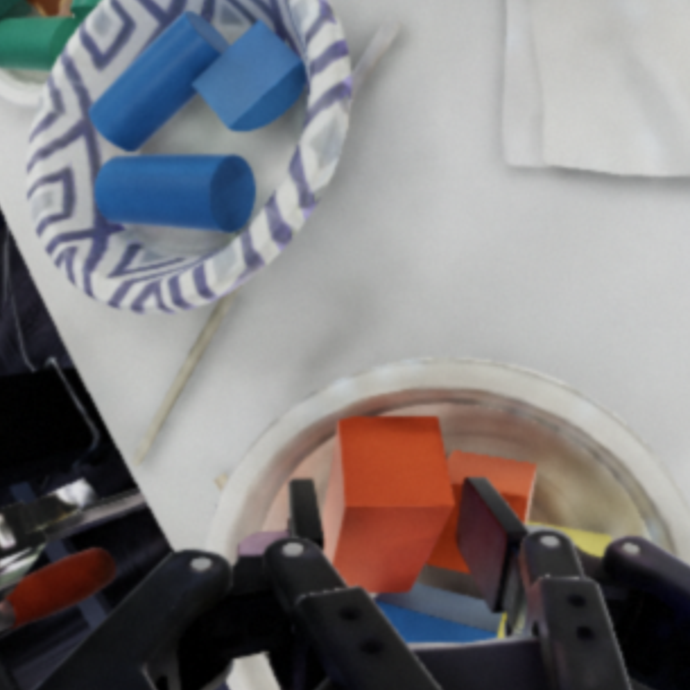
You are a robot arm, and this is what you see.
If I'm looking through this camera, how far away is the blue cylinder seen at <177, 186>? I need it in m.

0.21 m

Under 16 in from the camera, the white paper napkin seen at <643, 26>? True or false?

true

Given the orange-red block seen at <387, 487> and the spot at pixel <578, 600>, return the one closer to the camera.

the spot at pixel <578, 600>

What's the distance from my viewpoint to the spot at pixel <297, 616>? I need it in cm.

10 cm

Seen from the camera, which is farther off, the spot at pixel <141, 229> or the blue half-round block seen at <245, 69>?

the spot at pixel <141, 229>

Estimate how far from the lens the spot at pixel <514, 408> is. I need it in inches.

6 in

